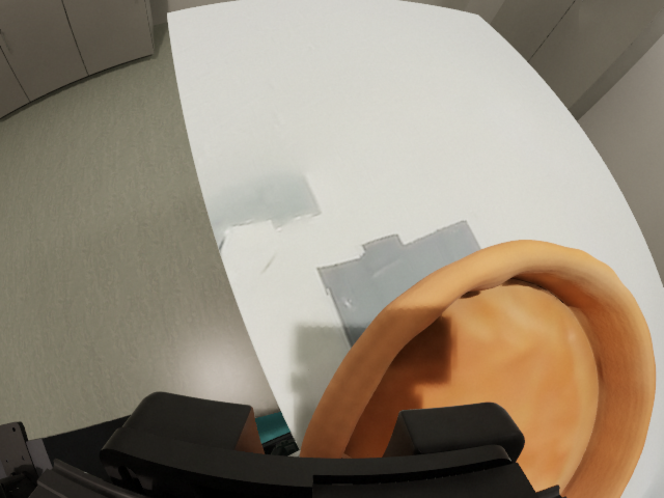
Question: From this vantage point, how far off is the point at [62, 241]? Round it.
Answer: 92 cm

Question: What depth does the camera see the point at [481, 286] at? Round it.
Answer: 12 cm

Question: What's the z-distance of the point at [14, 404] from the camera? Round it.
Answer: 65 cm

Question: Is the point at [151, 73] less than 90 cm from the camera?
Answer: no

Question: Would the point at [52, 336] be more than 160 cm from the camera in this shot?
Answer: no

